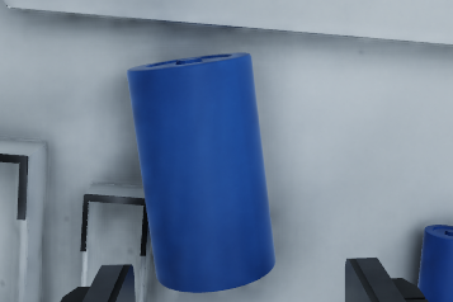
(1) Whats the length of the thick blue cylinder
(Unit: inches) No need to be exact. Number only.
Solution: 2
(2) How far does the camera sit from the thick blue cylinder? (Unit: inches) No need to be exact. Number only.
Solution: 6
(3) Would a 0.6 inches slot accommodate the thick blue cylinder widthwise?
Solution: no
